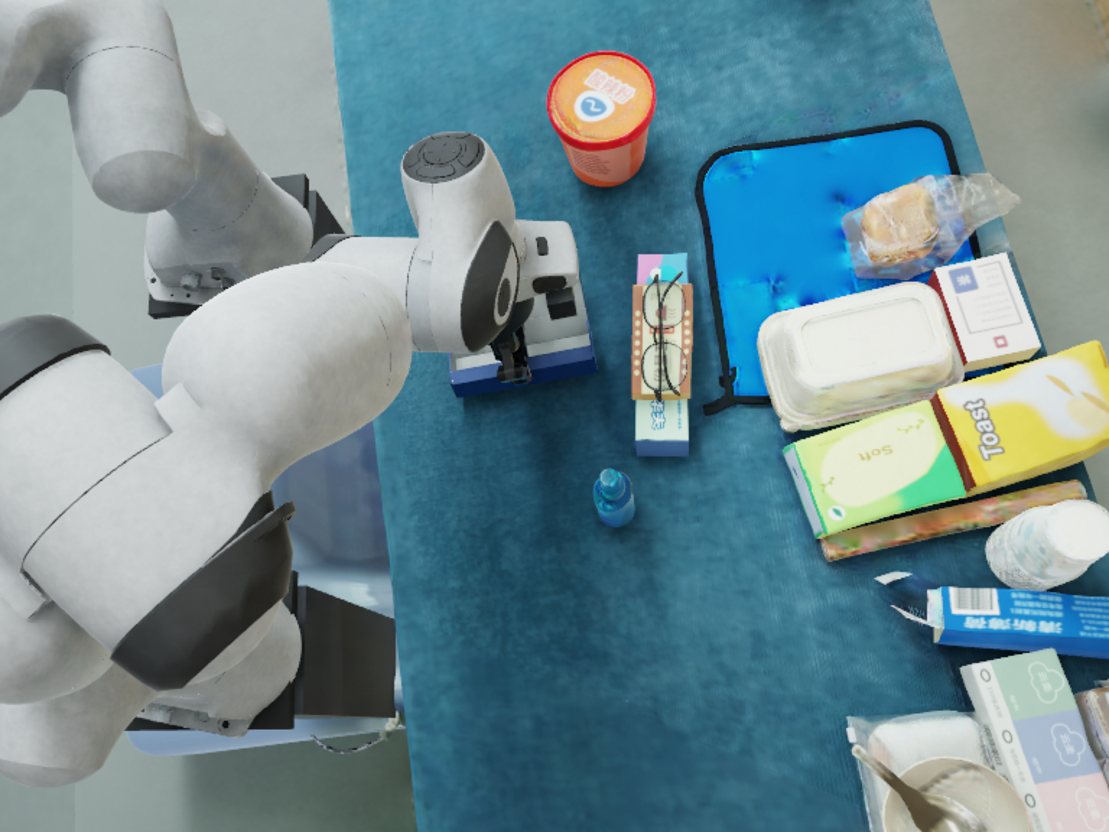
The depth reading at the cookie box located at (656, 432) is one hundred seven centimetres.
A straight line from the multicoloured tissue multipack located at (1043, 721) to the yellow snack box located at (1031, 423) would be twenty-seven centimetres long.
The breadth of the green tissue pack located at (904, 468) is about nine centimetres.
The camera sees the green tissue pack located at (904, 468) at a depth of ninety-eight centimetres.
